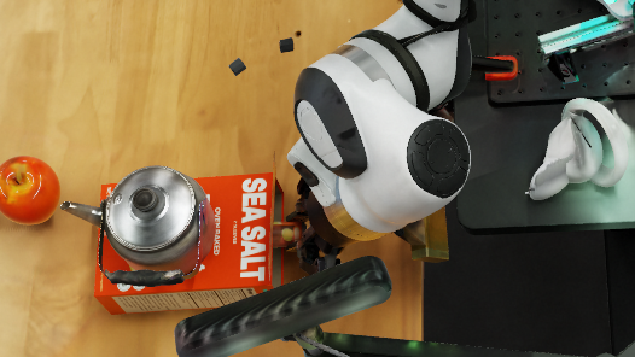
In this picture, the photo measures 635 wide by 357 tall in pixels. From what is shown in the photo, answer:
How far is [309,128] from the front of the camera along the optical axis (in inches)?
51.09

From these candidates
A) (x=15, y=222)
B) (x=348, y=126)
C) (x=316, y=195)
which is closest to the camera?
(x=348, y=126)

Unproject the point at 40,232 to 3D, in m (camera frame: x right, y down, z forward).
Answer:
(-0.321, 0.062, 1.652)

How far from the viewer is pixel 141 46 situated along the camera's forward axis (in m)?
1.734

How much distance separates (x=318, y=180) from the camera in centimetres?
136.1

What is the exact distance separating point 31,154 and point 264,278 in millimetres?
364

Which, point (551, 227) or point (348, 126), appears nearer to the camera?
point (348, 126)

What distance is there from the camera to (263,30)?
1.713m

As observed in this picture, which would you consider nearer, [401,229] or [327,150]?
[327,150]

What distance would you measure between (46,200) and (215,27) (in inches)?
12.09

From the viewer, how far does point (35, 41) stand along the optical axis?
176.4 centimetres

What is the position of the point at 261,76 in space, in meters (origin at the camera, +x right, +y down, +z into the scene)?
(-0.067, -0.122, 1.687)

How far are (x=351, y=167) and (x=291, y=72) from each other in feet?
1.388

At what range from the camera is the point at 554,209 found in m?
1.552

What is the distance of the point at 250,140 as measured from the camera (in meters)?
1.653

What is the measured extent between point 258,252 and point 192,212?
0.095m

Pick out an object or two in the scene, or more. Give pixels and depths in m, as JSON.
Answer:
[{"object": "silver pot", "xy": [194, 245], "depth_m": 1.489}, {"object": "white electronic gadget", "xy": [571, 144], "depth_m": 1.526}, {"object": "red apple", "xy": [24, 193], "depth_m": 1.584}, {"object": "silver lid", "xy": [158, 210], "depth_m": 1.475}]

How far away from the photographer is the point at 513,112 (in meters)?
1.611
